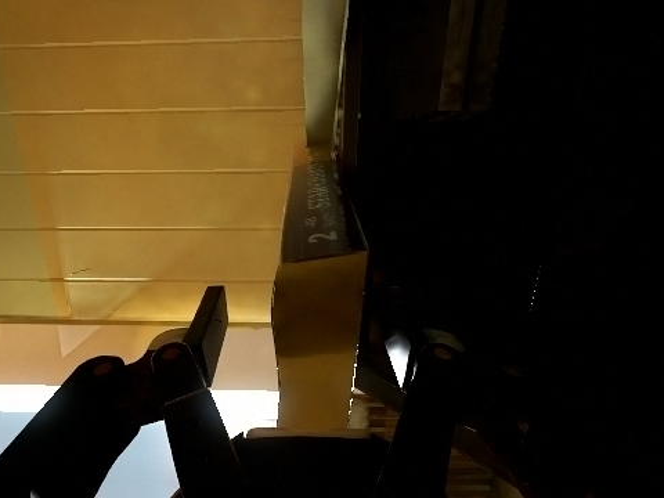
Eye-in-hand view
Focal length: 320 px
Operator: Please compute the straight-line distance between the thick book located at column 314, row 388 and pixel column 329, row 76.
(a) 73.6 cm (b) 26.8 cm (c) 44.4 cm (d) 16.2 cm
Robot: d
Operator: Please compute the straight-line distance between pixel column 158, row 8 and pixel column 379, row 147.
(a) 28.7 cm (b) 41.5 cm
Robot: b
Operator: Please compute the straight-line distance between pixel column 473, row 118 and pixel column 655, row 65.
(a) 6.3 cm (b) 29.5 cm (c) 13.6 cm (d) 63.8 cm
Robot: c
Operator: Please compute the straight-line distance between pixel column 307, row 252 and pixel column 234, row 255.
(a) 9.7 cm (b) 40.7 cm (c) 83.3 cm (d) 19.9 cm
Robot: b
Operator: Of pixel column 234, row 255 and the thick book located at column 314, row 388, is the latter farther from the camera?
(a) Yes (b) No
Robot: b
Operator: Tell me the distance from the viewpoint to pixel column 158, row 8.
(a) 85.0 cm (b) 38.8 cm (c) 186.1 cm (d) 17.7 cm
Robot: b
